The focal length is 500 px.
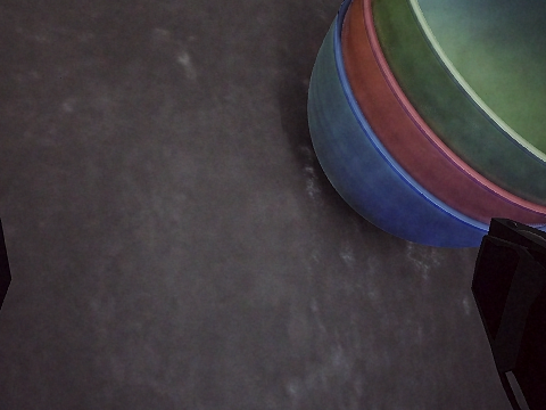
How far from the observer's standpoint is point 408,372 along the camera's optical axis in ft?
0.834

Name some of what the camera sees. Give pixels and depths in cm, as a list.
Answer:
- blue bowl (394, 210): 22.2 cm
- orange-pink bowl (381, 108): 19.7 cm

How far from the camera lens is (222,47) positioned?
0.289 m

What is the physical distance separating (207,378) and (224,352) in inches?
0.53

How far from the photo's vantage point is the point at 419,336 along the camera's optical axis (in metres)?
0.266

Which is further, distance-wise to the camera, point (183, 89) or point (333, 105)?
point (183, 89)

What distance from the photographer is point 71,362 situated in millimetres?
187

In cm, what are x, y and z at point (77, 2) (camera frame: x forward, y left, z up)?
(25.6, 10.3, 10.6)

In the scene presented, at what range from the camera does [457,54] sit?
285mm

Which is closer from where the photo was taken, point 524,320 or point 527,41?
point 524,320

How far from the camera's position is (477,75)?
0.940 feet

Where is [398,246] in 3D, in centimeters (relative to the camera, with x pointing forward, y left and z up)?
(28.6, -7.0, -2.3)

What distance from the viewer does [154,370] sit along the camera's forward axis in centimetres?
20.0

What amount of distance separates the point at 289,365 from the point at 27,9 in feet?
0.702

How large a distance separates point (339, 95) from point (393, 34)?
0.035m

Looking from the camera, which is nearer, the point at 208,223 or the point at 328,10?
the point at 208,223

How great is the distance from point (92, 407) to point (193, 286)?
64 millimetres

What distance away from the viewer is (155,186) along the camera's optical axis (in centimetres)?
23.3
